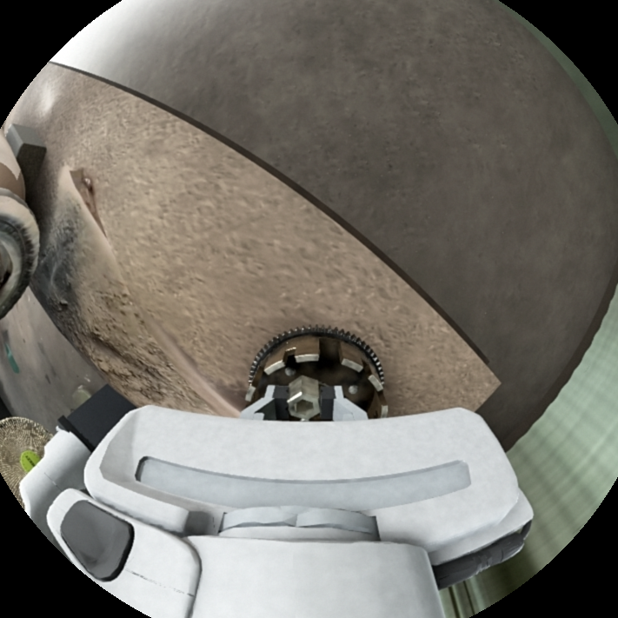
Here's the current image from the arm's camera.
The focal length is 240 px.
> Measured from the camera, is the small hollow metal hexagon near (301, 408) farther than the spot at (322, 330)?
No
> Measured from the camera, is the spot at (215, 450) farther than the spot at (438, 498)?
Yes
> Measured from the camera, is the spot at (300, 343) farther than the spot at (466, 475)?
Yes
> What is the depth value of the spot at (170, 481)? Answer in a sentence.
Its depth is about 0.072m.
> I want to know how far the spot at (215, 450) is from the small hollow metal hexagon near (301, 408). Tell me briefly.
Best guess: 0.075m.
> I want to know how far the spot at (300, 343) is from the spot at (214, 461). Answer in a sentence.
My estimate is 0.101m.
> What depth does the camera see the spot at (214, 461) at? Answer in a sentence.
The depth is 0.085m.
